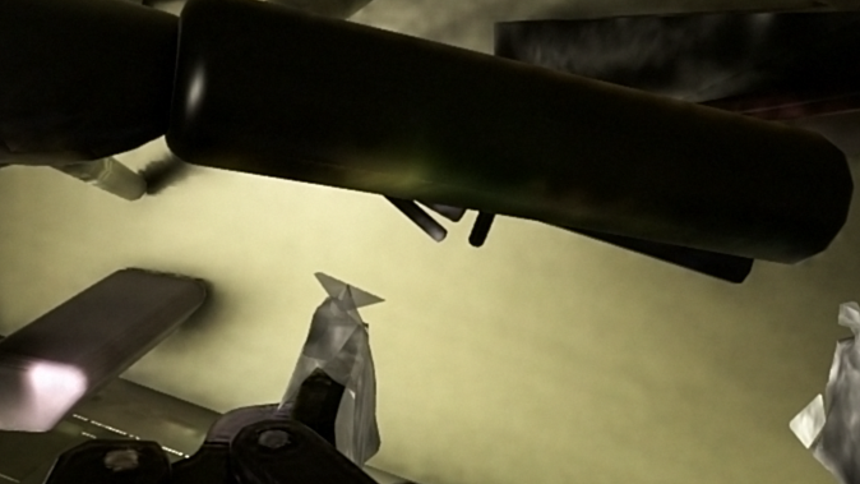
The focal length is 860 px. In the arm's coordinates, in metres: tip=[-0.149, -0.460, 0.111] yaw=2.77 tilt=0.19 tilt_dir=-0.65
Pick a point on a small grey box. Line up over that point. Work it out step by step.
Small grey box: pixel (3, 393)
Spot straight below the gripper: (595, 210)
Gap right in the image ~ -0.163 m
Gap up in the image ~ -0.050 m
Image right, in the arm's axes = (cos(yaw), sin(yaw)) = (cos(2.77), sin(2.77)) = (-0.932, 0.363)
Image up, in the arm's axes = (-sin(yaw), cos(yaw)) = (-0.363, -0.932)
Move = gap right * image right + gap up * image up = -0.163 * (-0.932, 0.363) + (-0.050) * (-0.363, -0.932) = (0.170, -0.013) m
Goal = tip + move = (-0.149, -0.460) + (0.170, -0.013) = (0.021, -0.473) m
Length of the move = sqrt(0.170**2 + (-0.013)**2) = 0.170 m
Lined up already (within 0.02 m)? 0.170 >= 0.02, so no
